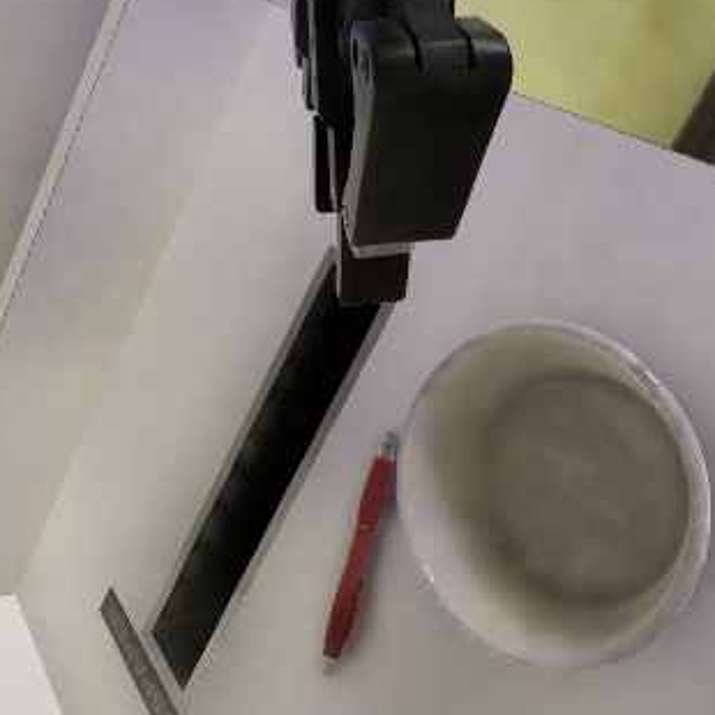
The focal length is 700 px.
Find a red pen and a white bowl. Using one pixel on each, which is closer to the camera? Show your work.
Red pen: pixel (342, 635), depth ~ 38.1 cm
White bowl: pixel (584, 570), depth ~ 29.8 cm
Compare the depths: 29.8 < 38.1
Answer: white bowl
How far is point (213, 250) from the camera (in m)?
0.534
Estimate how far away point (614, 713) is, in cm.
29.3
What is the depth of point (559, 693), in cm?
30.9
